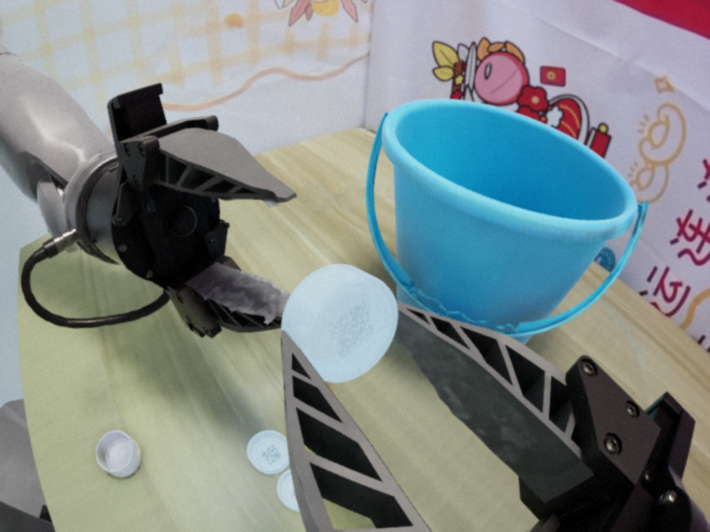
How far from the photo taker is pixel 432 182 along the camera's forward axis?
199 millimetres

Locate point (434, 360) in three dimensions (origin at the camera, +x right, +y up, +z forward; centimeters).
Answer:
(2.3, -2.7, 9.8)

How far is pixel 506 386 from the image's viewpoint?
80 millimetres

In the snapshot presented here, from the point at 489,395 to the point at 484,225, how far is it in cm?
13.5

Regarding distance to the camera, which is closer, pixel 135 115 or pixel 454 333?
pixel 454 333

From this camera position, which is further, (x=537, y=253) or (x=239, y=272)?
(x=537, y=253)

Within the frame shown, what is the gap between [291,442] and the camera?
63 millimetres

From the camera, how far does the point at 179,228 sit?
0.543 feet

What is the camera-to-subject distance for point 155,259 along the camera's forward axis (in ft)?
0.535

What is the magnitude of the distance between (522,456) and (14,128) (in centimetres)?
36.9

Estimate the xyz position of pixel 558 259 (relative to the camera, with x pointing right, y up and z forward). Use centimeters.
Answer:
(12.8, 0.4, 20.2)

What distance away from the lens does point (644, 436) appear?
2.44 inches

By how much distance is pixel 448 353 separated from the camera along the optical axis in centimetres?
9.3

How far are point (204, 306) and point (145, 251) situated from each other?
0.043 metres

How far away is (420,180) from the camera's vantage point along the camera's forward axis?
20.7 centimetres

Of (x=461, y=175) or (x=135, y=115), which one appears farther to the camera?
(x=461, y=175)

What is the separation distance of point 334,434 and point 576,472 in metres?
0.060
